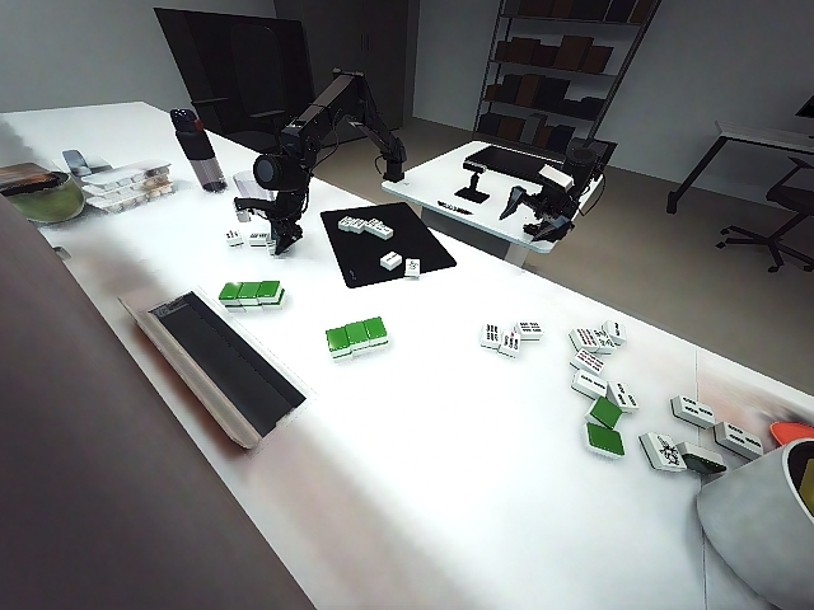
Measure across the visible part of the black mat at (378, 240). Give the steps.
Real size ≈ 28.6 cm
Edges: (333, 251), (429, 230)
Size in the image = √((429 - 333)² + (251 - 230)²) = 98 px
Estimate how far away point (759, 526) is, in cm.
26.9
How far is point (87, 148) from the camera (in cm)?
105.4
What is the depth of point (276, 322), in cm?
51.4
